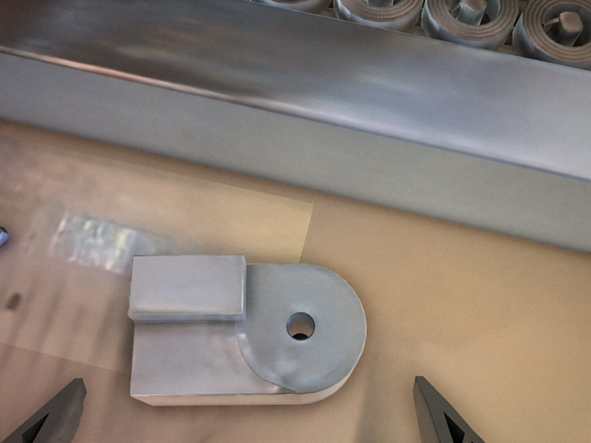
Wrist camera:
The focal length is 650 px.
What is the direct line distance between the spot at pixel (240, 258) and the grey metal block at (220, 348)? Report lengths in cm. Straight line: 1.8 cm.
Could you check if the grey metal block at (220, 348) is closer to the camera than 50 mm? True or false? false
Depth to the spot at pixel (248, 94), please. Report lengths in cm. About 13.0 cm from the camera.
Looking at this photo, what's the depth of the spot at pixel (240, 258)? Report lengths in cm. 12.6 cm, roughly.
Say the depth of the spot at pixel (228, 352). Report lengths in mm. Close to 126 mm.
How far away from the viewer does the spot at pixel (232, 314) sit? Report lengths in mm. Maybe 123 mm.
